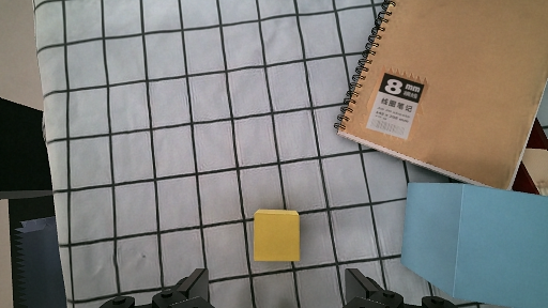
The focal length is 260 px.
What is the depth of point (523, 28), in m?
0.226
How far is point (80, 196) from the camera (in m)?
0.230
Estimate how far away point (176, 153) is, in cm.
23.8
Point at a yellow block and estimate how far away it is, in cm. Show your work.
Location: (280, 241)
Endpoints: (276, 209), (276, 260)
Apparent span = 260 - 209 = 51 px
Actual span ≈ 3.8 cm
Distance = focal length × actual span / apparent span = 260 × 3.8 / 51 = 19.4 cm
